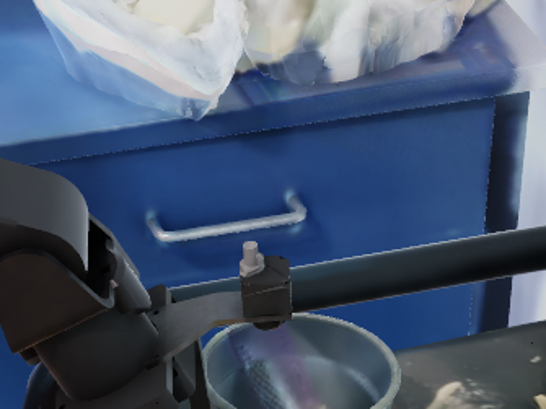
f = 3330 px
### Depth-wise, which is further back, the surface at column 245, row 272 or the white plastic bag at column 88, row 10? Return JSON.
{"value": "white plastic bag at column 88, row 10"}

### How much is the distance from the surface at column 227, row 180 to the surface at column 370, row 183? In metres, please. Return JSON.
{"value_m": 0.11}

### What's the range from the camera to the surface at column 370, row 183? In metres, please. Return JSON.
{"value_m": 2.29}

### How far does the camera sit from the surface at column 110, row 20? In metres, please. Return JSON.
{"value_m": 2.16}

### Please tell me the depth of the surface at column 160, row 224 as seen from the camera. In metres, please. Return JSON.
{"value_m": 2.24}

